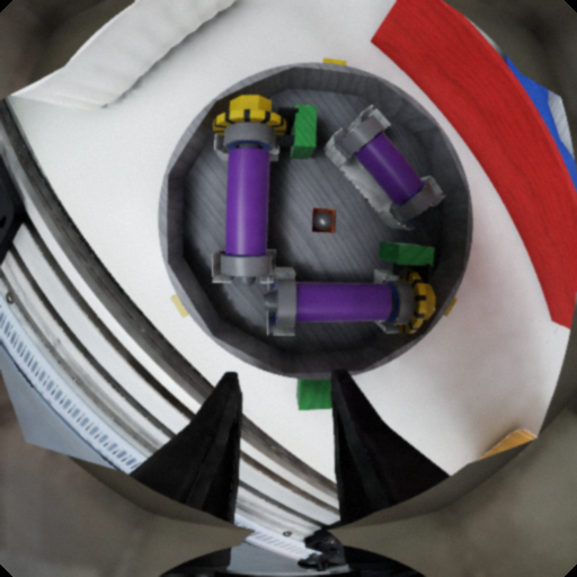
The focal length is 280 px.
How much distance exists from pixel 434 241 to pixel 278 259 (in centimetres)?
9.0

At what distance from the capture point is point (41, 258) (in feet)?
0.463

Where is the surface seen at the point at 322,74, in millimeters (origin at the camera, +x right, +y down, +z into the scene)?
(16, -100, 101)

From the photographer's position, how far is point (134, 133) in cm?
13.1

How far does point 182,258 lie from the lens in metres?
0.130

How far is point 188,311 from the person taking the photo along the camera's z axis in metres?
0.116

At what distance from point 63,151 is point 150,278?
0.115m

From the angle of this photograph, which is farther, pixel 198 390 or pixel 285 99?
pixel 198 390

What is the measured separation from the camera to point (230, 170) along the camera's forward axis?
10.3 cm

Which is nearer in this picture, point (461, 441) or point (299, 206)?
point (299, 206)

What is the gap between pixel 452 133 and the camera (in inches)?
5.65

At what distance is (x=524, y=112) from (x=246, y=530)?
179mm

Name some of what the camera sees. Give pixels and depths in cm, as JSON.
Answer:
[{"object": "short purple cylinder", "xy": [394, 180], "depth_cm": 10.7}, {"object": "yellow knob", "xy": [243, 107], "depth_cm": 9.5}]

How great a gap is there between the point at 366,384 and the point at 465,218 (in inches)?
4.99

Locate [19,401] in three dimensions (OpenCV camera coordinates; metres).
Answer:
(-0.265, 0.112, 0.161)

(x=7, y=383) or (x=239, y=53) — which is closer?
(x=239, y=53)

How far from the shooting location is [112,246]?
0.146 meters

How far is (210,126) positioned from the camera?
110mm
